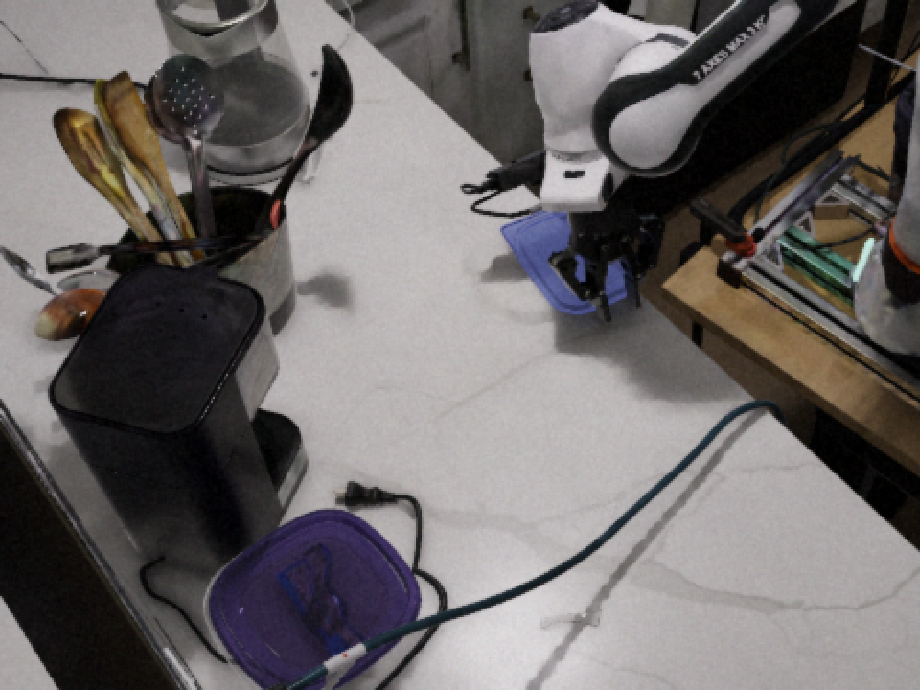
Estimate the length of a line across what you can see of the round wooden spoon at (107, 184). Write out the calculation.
Real size ≈ 13.8 cm
Edges: (66, 107), (134, 233)
Apparent size = √((134 − 66)² + (233 − 107)²) = 143 px
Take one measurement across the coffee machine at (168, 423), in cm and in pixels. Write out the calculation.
Real size ≈ 18.5 cm
Edges: (90, 470), (279, 359)
Apparent size = √((279 − 90)² + (470 − 359)²) = 219 px
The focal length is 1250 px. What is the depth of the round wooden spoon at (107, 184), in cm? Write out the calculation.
Depth = focal length × real size ÷ apparent size = 1250 × 13.8 ÷ 143 = 120.6 cm
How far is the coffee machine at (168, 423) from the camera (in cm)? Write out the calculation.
Depth = focal length × real size ÷ apparent size = 1250 × 18.5 ÷ 219 = 105.6 cm
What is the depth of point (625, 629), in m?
1.197
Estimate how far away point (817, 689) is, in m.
1.169
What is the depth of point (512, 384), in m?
1.361
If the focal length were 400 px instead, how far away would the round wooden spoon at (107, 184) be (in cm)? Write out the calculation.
Depth = focal length × real size ÷ apparent size = 400 × 13.8 ÷ 143 = 38.6 cm
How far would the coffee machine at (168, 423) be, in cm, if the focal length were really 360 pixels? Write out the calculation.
Depth = focal length × real size ÷ apparent size = 360 × 18.5 ÷ 219 = 30.4 cm
